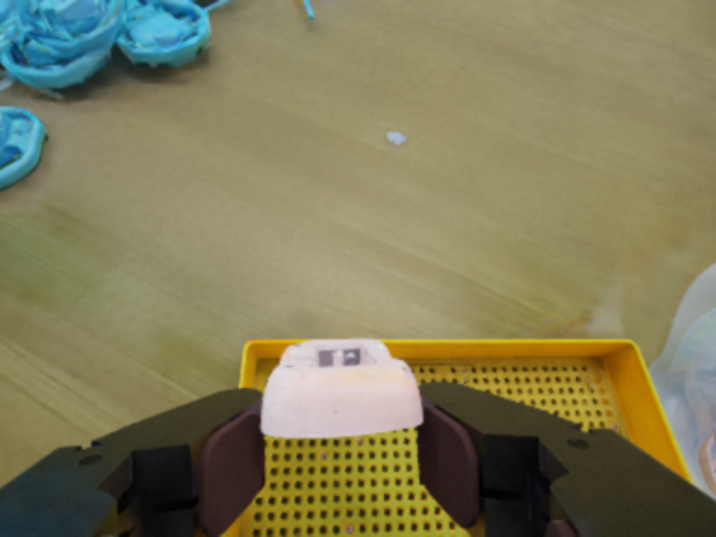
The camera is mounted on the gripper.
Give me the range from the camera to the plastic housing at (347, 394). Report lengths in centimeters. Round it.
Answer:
11
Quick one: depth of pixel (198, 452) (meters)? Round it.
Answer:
0.10
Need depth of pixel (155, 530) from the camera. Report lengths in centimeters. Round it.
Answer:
10
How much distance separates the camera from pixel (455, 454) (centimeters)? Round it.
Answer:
11
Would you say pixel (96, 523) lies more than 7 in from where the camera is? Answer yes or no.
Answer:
No.
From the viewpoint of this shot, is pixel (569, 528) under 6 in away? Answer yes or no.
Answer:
Yes.
